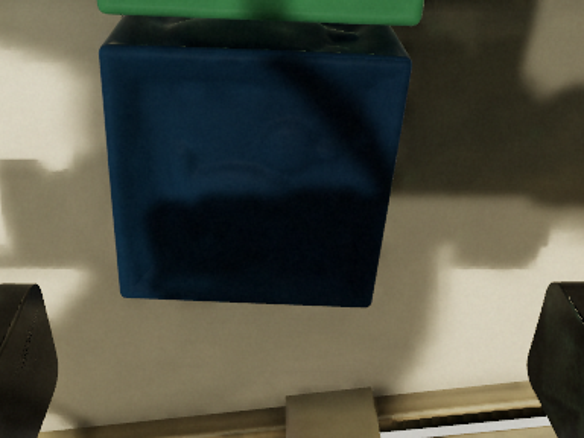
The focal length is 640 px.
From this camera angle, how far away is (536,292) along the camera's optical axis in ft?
0.683

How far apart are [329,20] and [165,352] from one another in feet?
0.467

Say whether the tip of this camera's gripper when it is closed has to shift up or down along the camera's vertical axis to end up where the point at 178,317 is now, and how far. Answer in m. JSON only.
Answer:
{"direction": "down", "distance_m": 0.020}

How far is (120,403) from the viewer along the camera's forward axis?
22.9cm

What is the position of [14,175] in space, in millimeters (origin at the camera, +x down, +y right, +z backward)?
(-12, -79, -179)

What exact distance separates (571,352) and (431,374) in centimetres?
13.0

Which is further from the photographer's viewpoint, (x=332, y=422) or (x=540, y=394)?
(x=332, y=422)

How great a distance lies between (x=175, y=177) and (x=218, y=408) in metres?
0.133

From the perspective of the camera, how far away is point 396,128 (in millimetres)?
117

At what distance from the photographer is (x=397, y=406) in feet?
0.741

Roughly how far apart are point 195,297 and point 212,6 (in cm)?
6.0

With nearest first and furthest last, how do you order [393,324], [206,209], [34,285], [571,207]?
[34,285]
[206,209]
[571,207]
[393,324]

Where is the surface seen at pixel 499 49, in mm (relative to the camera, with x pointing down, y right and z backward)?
(-43, 52, -166)

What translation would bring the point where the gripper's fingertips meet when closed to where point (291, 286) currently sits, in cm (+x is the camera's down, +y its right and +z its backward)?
(0.3, 0.0, -1.5)

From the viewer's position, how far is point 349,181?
126mm

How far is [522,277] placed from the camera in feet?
0.671

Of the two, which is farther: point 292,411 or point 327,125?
point 292,411

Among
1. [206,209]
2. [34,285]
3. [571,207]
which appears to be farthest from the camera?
[571,207]

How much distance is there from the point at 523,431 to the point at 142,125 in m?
0.163

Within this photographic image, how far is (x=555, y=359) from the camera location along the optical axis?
10.6 cm

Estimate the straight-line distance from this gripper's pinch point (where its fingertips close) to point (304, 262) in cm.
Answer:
1.5

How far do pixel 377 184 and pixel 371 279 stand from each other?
22mm

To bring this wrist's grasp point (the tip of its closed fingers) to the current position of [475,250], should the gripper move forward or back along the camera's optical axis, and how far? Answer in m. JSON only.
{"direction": "forward", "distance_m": 0.077}

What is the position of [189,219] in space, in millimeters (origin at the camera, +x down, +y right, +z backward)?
(0, -21, -129)

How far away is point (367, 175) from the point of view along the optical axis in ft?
0.407

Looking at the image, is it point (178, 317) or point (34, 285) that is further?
point (178, 317)

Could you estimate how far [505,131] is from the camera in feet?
0.584
